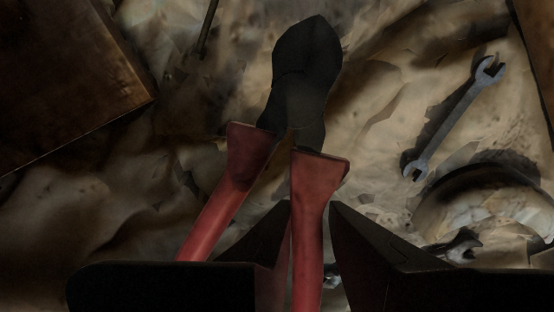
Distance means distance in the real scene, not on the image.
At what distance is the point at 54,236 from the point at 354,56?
0.259 metres

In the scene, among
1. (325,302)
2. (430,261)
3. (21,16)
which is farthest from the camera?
(325,302)

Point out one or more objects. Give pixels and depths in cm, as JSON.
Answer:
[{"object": "thin metal rod", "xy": [207, 23], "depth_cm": 15.5}, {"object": "small wrench", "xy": [426, 151], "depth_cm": 16.6}, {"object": "red-handled pliers", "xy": [291, 94], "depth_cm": 9.4}]

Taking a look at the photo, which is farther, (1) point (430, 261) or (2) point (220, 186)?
(2) point (220, 186)

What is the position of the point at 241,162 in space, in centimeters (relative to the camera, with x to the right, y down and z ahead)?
(-1.3, 0.2, 9.7)

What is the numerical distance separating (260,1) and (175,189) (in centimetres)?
13.6

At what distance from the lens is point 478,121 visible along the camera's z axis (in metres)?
0.164

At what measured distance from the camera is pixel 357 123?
0.160 meters

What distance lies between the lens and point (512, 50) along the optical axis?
14.9cm

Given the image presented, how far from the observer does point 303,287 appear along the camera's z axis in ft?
0.329

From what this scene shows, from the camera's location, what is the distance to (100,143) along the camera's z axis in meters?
0.185

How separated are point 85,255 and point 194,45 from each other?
0.610 feet

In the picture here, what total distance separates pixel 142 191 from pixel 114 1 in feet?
0.416

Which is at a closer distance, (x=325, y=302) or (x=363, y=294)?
(x=363, y=294)

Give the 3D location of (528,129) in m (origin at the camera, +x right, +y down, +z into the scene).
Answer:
(0.165, -0.017, 0.170)

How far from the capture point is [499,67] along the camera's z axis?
0.484 ft

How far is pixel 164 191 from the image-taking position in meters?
0.189

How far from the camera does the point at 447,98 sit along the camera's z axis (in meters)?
0.163
